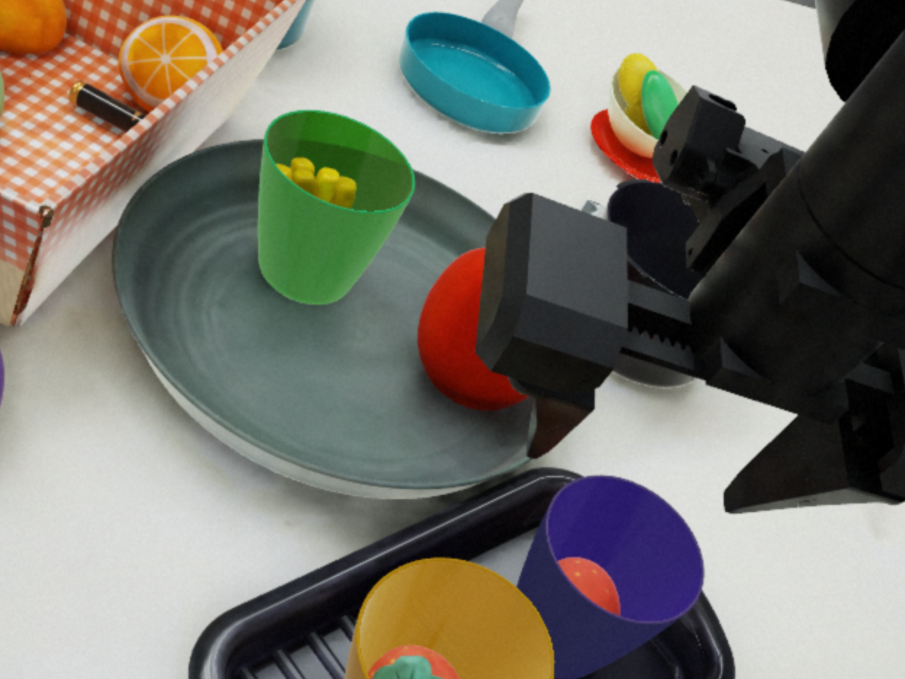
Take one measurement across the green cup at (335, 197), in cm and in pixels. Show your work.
Actual span ≈ 10.0 cm
Edges: (329, 303), (341, 114)
Apparent span = √((341 − 329)² + (303 − 114)²) = 189 px
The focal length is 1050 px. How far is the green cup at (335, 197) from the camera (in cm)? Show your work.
Distance = focal length × actual span / apparent span = 1050 × 10.0 / 189 = 55.6 cm
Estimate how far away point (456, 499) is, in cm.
54.9
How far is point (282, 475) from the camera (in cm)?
51.1
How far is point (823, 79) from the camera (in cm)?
111.5
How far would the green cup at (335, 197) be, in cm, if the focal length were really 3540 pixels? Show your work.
Distance = focal length × actual span / apparent span = 3540 × 10.0 / 189 = 187.3 cm
